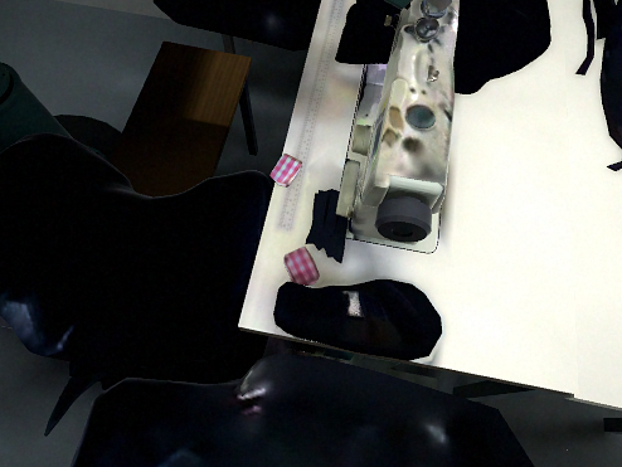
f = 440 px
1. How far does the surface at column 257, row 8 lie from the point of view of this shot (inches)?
48.4 inches
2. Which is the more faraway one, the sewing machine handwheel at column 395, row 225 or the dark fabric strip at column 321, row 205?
The dark fabric strip
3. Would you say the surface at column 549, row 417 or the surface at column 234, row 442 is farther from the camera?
The surface at column 549, row 417
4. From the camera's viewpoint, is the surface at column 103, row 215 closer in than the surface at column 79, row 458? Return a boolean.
False
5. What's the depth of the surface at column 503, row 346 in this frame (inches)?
27.6 inches
